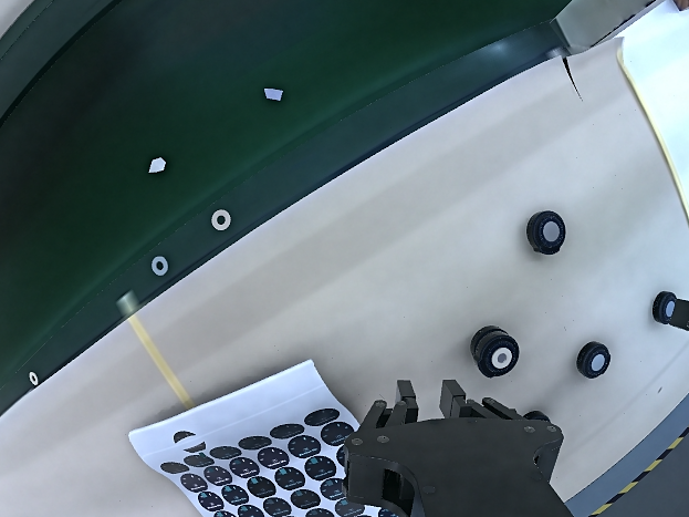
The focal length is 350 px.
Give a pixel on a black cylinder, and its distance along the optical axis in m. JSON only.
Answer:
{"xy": [480, 359], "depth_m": 0.211}

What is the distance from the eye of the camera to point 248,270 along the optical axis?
0.774 feet

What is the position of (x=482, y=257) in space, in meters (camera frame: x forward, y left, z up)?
(0.232, -0.095, 0.001)

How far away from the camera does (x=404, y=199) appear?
0.757 feet

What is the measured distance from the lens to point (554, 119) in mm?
223

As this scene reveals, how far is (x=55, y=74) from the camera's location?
9.41 inches

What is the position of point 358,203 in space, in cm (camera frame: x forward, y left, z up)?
(23.1, -0.9, 3.6)

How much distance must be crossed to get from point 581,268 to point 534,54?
17.2 centimetres

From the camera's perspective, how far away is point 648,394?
0.773 ft

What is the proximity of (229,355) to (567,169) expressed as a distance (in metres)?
0.288

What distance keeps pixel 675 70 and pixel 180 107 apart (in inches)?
18.66

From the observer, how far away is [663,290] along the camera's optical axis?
0.751ft

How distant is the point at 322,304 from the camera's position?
0.237 meters

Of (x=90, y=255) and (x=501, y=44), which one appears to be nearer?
(x=501, y=44)

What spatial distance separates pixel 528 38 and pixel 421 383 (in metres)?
0.282

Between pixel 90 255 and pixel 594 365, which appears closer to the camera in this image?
pixel 594 365

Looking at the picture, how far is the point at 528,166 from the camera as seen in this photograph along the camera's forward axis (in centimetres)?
22.7
